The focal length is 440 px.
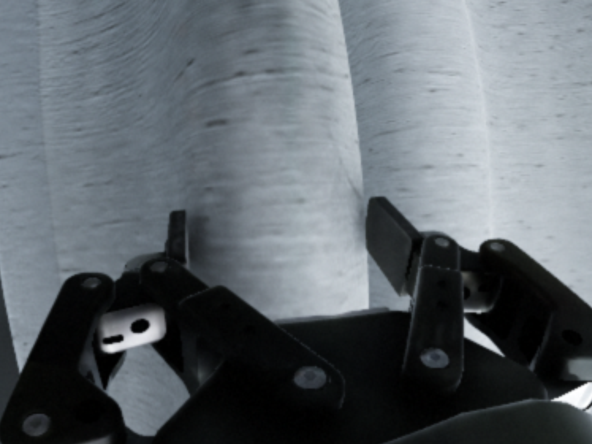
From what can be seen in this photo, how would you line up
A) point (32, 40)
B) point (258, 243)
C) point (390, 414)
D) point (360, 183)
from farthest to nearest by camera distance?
point (32, 40) → point (360, 183) → point (258, 243) → point (390, 414)

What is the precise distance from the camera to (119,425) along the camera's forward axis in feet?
0.23

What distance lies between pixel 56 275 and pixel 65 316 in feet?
0.53

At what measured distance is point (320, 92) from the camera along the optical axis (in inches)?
5.46

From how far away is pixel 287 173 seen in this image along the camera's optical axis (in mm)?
135

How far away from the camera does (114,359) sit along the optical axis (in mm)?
111

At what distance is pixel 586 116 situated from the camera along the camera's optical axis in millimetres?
292

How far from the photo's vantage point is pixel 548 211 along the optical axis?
31.6 cm

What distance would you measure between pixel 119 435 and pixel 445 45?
254mm

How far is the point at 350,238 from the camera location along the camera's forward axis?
15.7 centimetres

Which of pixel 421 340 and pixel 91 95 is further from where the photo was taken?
pixel 91 95

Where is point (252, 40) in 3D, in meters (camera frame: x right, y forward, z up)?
(-0.012, 0.131, 0.057)

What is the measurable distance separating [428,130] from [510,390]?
0.607 feet

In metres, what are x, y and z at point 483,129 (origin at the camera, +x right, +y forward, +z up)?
(0.118, 0.255, 0.054)

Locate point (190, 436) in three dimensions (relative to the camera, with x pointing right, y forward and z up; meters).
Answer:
(-0.017, 0.069, -0.038)

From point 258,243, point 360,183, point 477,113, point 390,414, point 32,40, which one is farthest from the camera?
point 477,113

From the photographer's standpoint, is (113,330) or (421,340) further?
(113,330)

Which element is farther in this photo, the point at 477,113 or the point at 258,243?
the point at 477,113

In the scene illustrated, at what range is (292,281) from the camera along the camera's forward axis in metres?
0.14

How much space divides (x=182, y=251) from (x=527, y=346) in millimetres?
108

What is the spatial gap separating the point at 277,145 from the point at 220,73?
3.0 cm

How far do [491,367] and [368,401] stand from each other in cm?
3.0

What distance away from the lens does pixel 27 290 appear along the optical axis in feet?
0.73
